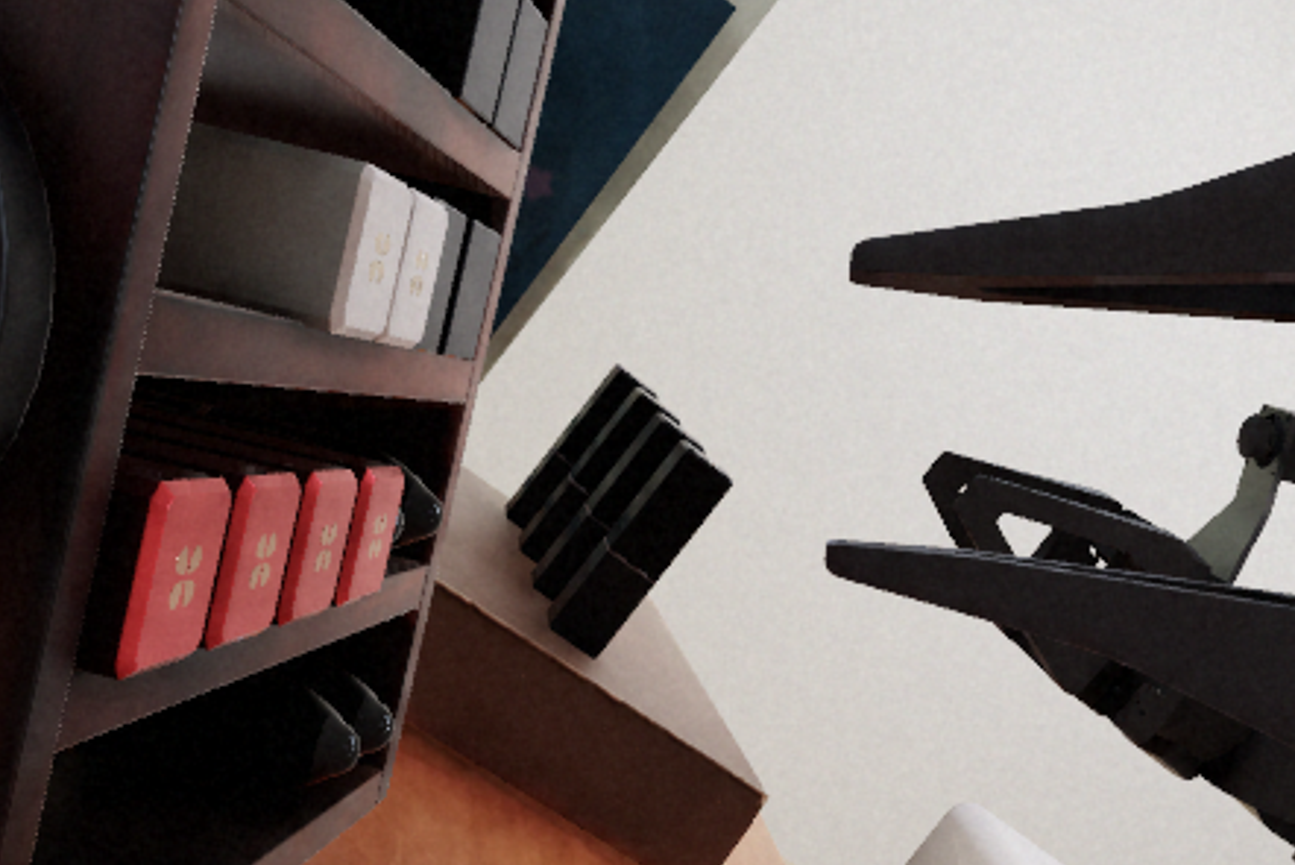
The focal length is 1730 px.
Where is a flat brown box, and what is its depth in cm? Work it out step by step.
Position in the image: (520, 746)
Endpoints: (539, 800), (591, 718)
Apparent size = sqrt((591 - 539)**2 + (800 - 718)**2) = 97 px
Physical size ~ 3.3 cm
Depth = focal length * physical size / apparent size = 1730 * 3.3 / 97 = 58.9 cm
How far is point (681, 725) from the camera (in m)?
0.606
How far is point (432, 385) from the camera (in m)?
0.286
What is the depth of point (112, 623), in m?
0.170
